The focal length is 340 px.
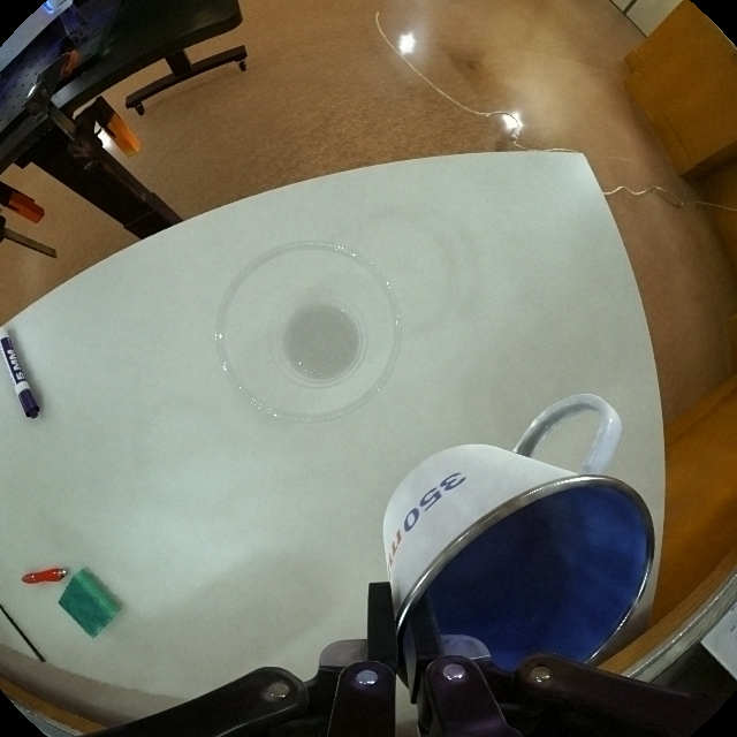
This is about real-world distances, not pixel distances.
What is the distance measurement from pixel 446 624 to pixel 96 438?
0.308 m

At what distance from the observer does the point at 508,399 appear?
252 mm

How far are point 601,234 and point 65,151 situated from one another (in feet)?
2.190

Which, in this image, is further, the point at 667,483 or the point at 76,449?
the point at 667,483

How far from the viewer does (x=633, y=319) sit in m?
0.262

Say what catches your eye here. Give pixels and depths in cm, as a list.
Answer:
- plastic cup (316, 308): 24.3 cm
- green sponge (89, 612): 20.5 cm

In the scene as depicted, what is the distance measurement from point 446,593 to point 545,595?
0.054 m

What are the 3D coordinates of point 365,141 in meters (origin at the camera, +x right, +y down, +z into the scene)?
(-0.010, -0.824, 1.030)

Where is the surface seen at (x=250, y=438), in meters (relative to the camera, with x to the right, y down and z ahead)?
(-0.089, 0.052, 0.240)

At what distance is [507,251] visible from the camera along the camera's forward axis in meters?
0.254

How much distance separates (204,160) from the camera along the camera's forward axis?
99.0cm

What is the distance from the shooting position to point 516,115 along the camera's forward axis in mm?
1076

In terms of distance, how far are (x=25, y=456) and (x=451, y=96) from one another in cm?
165.9

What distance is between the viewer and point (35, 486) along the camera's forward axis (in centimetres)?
22.3

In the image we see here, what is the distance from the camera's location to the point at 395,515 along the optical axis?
132 millimetres

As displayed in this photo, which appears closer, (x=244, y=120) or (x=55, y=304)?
(x=55, y=304)

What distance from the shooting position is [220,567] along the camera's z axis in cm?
23.6
